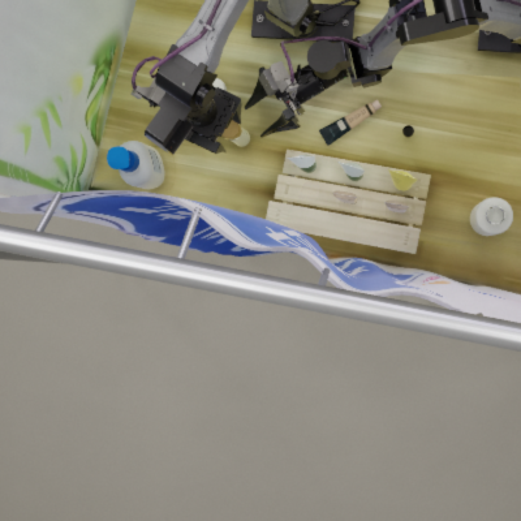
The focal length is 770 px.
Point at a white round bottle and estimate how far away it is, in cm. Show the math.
Location: (482, 219)
Edge pixels: (491, 197), (491, 235)
Size in pixels = 235 − 197 = 38 px
True size ≈ 7.0 cm
Depth = focal length × true size / size in pixels = 770 × 7.0 / 38 = 141.8 cm
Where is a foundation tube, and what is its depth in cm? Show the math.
Location: (327, 132)
Edge pixels: (323, 138), (378, 101)
Size in pixels = √((378 − 323)² + (138 − 101)²) = 66 px
True size ≈ 13.5 cm
Depth = focal length × true size / size in pixels = 770 × 13.5 / 66 = 157.5 cm
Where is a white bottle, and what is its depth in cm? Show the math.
Location: (142, 162)
Edge pixels: (135, 140), (135, 186)
Size in pixels = 186 − 140 = 46 px
True size ≈ 8.9 cm
Depth = focal length × true size / size in pixels = 770 × 8.9 / 46 = 149.0 cm
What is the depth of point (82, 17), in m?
1.462
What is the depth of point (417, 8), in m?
1.230
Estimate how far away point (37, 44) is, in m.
1.326
